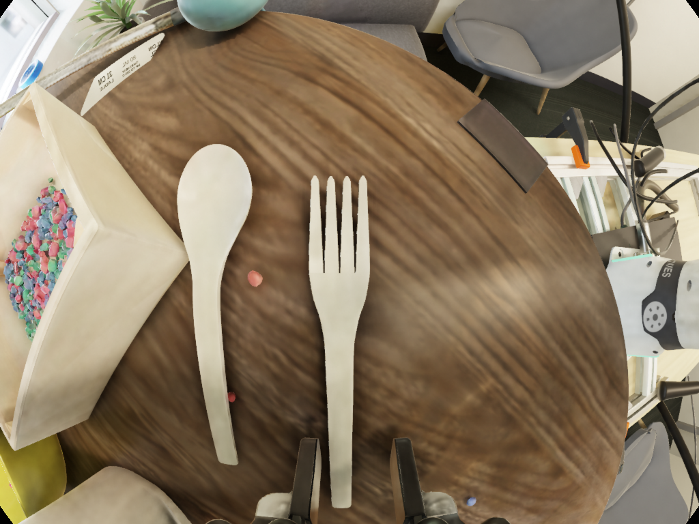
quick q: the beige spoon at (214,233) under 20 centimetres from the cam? Yep.
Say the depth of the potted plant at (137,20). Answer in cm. 47.5 centimetres.
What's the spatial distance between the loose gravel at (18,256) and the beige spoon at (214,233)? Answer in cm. 16.1 centimetres.
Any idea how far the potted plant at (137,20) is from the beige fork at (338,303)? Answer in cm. 99.4 centimetres.
